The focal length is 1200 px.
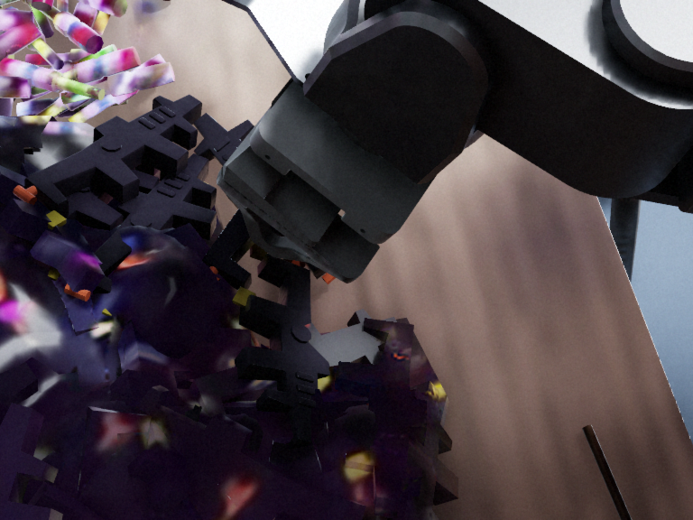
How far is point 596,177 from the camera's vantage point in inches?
15.30

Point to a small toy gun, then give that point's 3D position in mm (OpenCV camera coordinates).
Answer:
(292,368), at (-23, 46, 512)

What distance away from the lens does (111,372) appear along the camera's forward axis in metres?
0.504

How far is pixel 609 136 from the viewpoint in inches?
14.49

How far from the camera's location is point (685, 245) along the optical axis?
1.296 meters

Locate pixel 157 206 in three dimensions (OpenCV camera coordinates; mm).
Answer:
(-87, -25, 558)

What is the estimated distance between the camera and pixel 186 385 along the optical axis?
1.690 feet

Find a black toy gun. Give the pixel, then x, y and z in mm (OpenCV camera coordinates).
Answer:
[235, 230], at (-50, -13, 544)

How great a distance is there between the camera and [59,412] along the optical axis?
48.5 cm

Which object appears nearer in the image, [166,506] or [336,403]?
[166,506]

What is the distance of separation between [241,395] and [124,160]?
0.431 ft

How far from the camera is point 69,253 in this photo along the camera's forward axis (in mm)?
518

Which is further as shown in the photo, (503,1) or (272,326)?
(272,326)

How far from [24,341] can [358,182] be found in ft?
0.522

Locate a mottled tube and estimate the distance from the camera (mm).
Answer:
(145, 82), 592 mm

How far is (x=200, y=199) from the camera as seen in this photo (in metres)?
0.575

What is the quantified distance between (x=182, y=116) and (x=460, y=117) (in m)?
0.236

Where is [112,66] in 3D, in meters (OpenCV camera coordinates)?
(-0.116, -0.096, 0.595)

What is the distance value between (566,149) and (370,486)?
16.8cm

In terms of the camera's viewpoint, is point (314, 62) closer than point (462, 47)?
No
